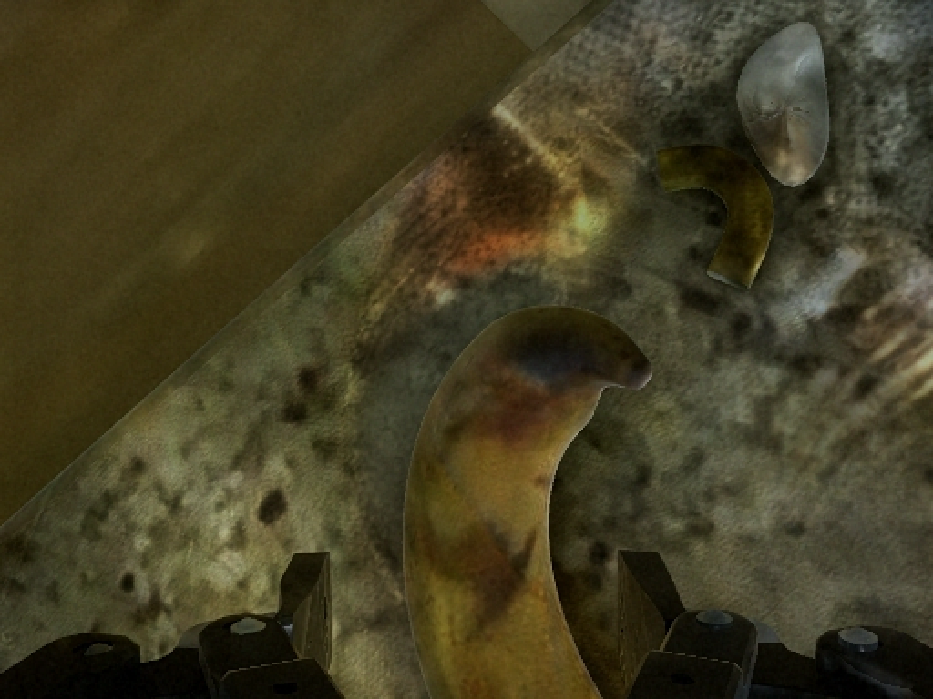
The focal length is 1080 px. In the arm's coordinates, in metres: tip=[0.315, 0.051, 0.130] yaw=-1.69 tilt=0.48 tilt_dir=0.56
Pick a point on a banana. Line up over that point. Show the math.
Banana: at (492, 632)
Spot straight below the gripper: (530, 601)
Offset right in the picture: about -0.006 m
Offset up in the picture: about -0.007 m
Picture right, in the arm's axes = (cos(yaw), sin(yaw)) = (cos(-1.69), sin(-1.69)) = (-0.119, -0.993)
Picture up, in the arm's axes = (-sin(yaw), cos(yaw)) = (0.993, -0.119)
Move = offset right * picture right + offset up * picture up = -0.006 * (-0.119, -0.993) + (-0.007) * (0.993, -0.119) = (-0.006, 0.007) m
New position = tip + move = (0.315, 0.051) + (-0.006, 0.007) = (0.309, 0.058) m
Length of the move = sqrt((-0.006)^2 + 0.007^2) = 0.009 m
Lined up to begin with (within 0.02 m)? 0.009 < 0.02, so yes
